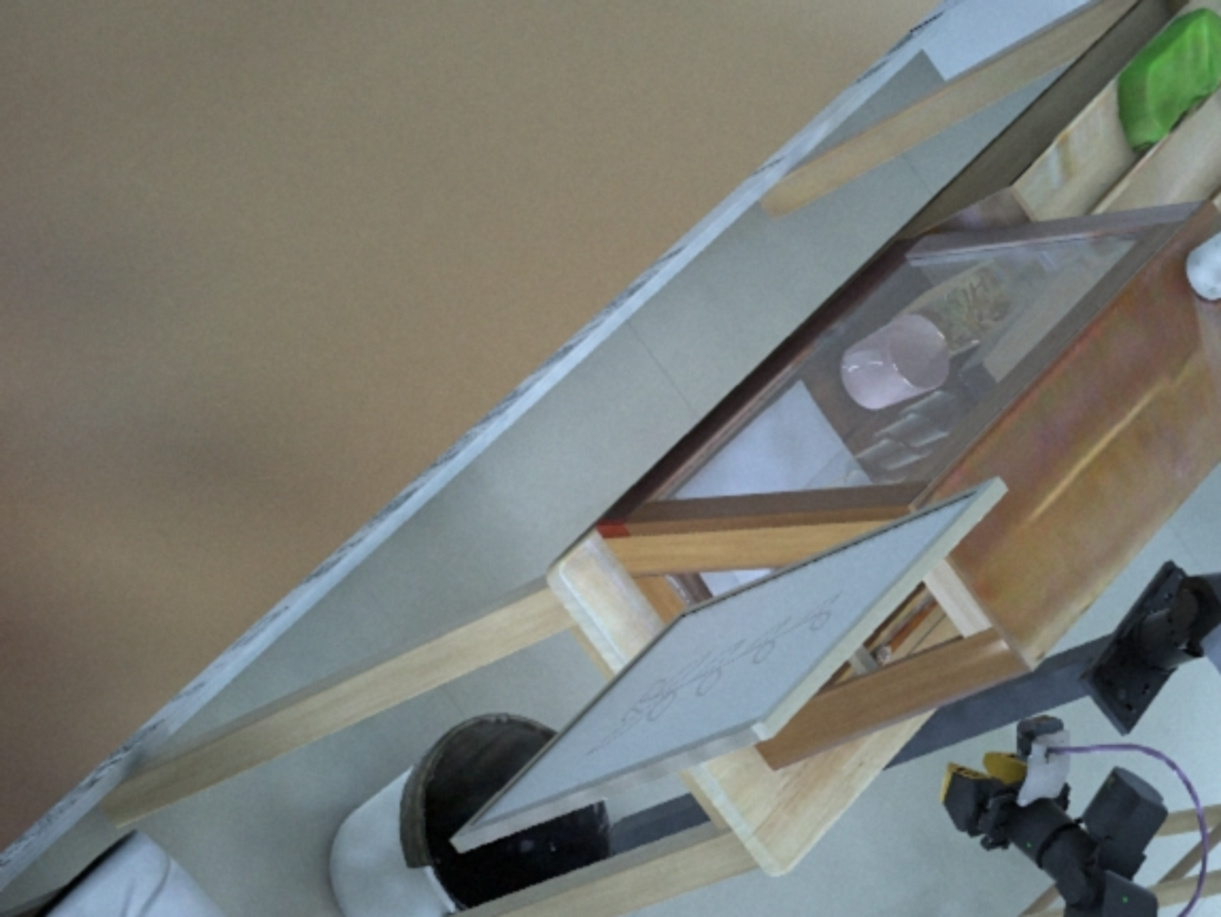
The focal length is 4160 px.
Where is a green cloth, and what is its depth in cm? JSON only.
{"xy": [1147, 88], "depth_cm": 448.4}
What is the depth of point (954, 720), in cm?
476.0
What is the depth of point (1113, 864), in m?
3.94
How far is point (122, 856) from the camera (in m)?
4.30
